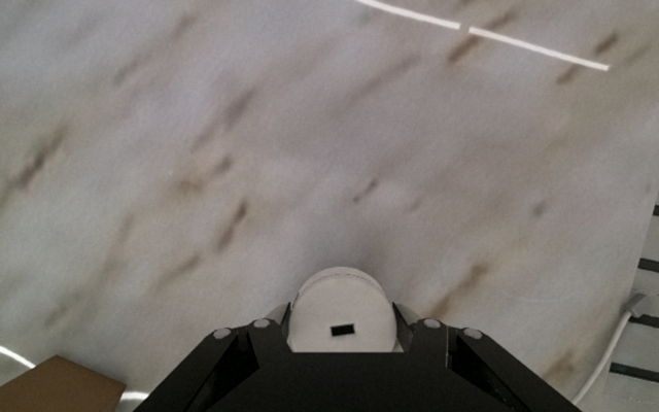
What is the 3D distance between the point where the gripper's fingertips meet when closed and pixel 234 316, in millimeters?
80

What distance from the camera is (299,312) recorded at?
0.455 feet

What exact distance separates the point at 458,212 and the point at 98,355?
27.9 centimetres

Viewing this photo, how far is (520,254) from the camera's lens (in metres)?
0.183

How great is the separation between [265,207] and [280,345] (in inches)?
4.21

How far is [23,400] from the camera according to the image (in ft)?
0.491

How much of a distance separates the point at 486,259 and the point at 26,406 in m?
0.300

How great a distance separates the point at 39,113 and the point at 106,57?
0.062 meters

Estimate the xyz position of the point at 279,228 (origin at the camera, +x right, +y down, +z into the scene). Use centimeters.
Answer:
(-3.6, 1.6, 18.3)

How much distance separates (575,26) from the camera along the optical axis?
176 millimetres

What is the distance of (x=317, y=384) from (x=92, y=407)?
0.623ft

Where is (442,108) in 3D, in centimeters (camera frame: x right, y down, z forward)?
(7.9, -6.8, 17.9)

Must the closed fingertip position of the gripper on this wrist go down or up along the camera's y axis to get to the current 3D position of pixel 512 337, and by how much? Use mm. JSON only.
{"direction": "down", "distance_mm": 29}

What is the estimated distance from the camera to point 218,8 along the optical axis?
0.581 ft

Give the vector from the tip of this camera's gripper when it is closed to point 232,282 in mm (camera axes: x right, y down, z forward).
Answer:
(-77, -11, 23)

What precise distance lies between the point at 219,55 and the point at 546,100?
23.0 cm

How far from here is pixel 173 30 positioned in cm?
17.7

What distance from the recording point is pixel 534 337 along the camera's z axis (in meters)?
0.184

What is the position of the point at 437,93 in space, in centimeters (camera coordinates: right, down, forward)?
(7.5, -7.9, 17.9)

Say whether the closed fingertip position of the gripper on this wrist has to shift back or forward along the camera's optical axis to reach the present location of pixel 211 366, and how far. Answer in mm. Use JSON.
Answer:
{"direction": "back", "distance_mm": 77}

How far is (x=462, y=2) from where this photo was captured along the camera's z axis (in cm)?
17.6

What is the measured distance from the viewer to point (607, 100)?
0.178 meters
